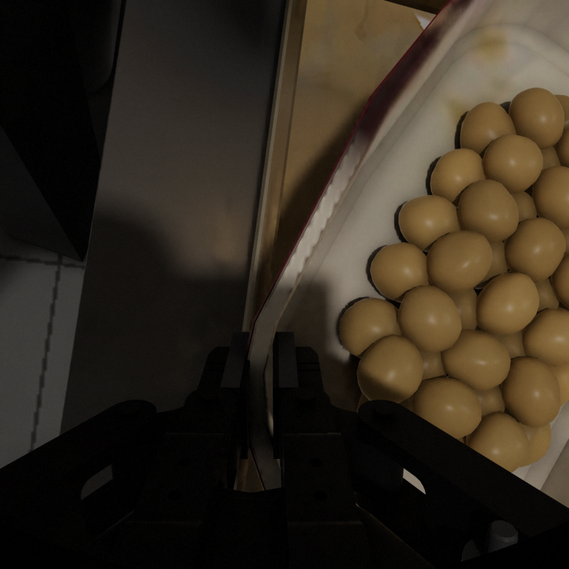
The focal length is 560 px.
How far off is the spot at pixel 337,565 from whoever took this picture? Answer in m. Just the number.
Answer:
0.080
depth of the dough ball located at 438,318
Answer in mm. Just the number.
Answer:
197
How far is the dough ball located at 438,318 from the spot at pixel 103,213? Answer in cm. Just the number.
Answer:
27.3
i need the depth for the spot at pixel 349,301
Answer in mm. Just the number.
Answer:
225
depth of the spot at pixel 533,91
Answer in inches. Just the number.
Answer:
8.8
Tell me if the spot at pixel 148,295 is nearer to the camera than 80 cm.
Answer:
yes
